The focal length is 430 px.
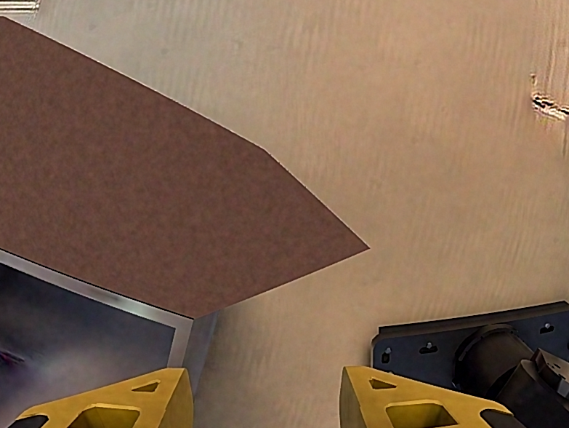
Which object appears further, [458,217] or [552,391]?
[458,217]

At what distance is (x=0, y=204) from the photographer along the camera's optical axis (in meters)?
0.128

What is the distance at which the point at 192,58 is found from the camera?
0.991 ft

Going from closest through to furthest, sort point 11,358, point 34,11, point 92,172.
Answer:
point 92,172 → point 34,11 → point 11,358

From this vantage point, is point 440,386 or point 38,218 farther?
point 440,386

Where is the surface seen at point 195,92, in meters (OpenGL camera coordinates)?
(-0.065, 0.089, -0.307)

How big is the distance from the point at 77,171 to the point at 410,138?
248 mm

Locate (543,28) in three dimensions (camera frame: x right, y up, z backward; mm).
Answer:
(215, 153, -292)

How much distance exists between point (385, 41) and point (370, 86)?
1.44 inches

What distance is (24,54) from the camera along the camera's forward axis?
119mm

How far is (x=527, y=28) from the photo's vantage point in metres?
0.293

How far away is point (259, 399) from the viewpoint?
0.353 meters

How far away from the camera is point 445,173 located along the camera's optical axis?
316mm

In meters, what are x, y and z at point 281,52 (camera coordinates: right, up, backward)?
(-0.001, 0.117, -0.301)

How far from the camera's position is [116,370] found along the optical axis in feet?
1.130

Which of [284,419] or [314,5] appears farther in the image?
[284,419]

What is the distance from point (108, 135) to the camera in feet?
0.407

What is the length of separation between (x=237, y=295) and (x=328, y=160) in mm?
199

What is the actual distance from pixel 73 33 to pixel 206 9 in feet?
0.360

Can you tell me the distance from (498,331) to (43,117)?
0.328 m

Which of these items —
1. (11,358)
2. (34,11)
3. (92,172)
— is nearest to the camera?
(92,172)

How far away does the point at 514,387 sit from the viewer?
211 mm

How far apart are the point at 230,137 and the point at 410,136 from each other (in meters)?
0.220
